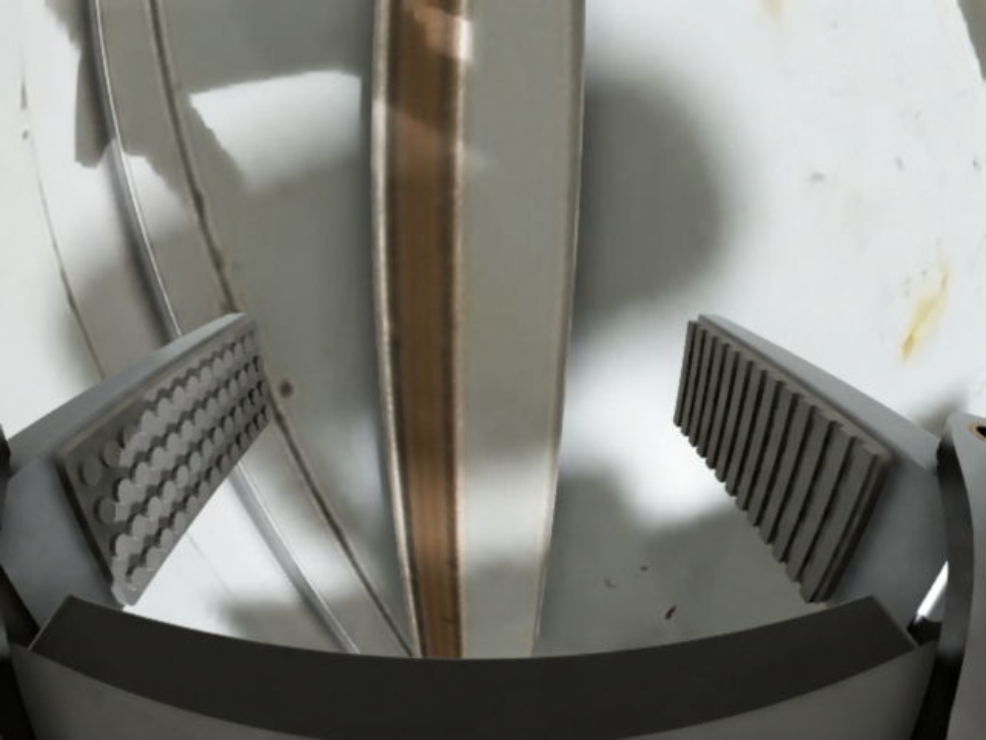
- Gripper pointing at the surface at (435, 30) with under 1.4 inches of offset from its axis? Yes or no?
- No
- I need to line up with the surface at (62, 224). How far sideways? Round it. Spell it out.
- Six inches to the left
- Measure the sideways offset of the surface at (903, 250) from the jaws. Round it. Spell it out.
- Six inches to the right
- How much distance separates the camera from the surface at (903, 250)? Round it. Spell it out.
- Five inches
